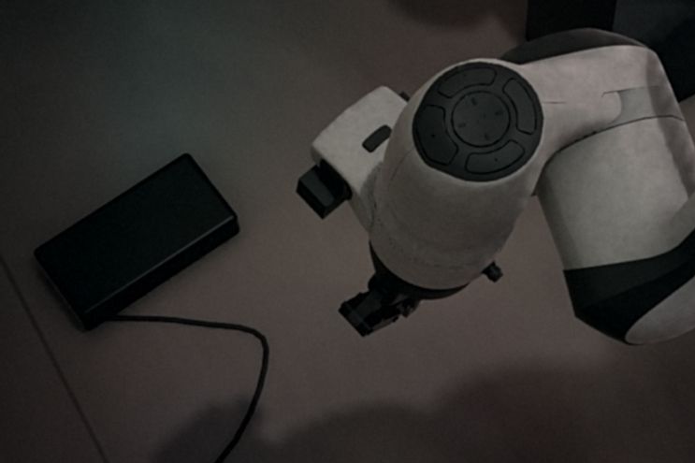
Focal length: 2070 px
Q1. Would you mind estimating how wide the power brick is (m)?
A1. 0.09

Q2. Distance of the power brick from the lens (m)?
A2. 1.99

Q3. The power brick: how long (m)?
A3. 0.18

